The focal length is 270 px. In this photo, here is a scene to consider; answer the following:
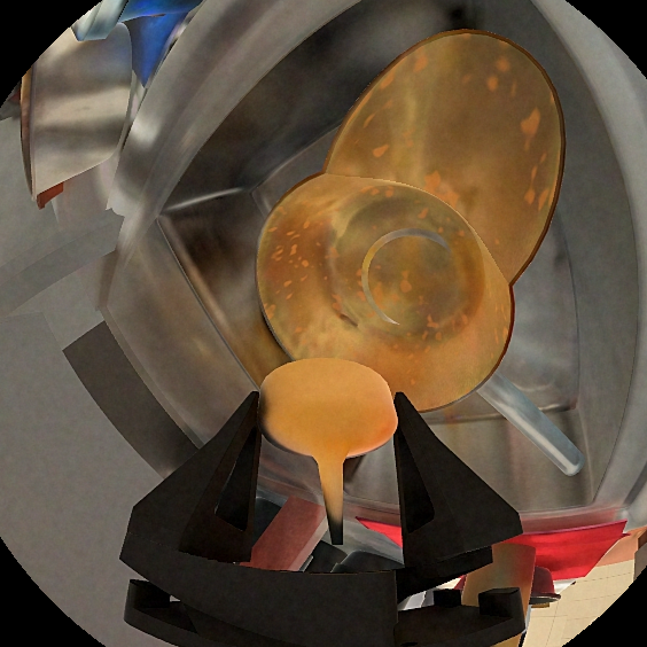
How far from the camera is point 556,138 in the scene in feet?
0.228

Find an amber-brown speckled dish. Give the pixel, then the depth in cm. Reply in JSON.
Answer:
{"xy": [458, 118], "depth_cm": 10.8}

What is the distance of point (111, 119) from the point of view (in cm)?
13.3

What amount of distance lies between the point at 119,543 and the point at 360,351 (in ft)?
1.055

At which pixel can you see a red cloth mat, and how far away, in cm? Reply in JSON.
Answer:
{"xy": [553, 539], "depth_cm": 13.8}

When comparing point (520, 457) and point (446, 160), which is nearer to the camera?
point (446, 160)

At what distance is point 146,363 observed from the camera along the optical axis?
45.9 centimetres

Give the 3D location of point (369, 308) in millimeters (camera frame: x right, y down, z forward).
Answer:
(50, -17, 289)

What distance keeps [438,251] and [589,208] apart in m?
0.139

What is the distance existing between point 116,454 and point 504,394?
0.400m

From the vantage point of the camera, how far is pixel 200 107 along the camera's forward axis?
118mm

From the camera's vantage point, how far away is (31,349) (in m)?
0.172

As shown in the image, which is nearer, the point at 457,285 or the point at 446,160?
the point at 446,160

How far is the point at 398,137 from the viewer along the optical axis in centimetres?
13.8

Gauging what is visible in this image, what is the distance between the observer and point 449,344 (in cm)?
24.6

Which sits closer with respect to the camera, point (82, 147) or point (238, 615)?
point (238, 615)

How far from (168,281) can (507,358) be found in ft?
1.141

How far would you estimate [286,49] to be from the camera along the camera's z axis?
3.18 inches

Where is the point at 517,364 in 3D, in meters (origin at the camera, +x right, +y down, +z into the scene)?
(0.199, 0.042, 0.229)
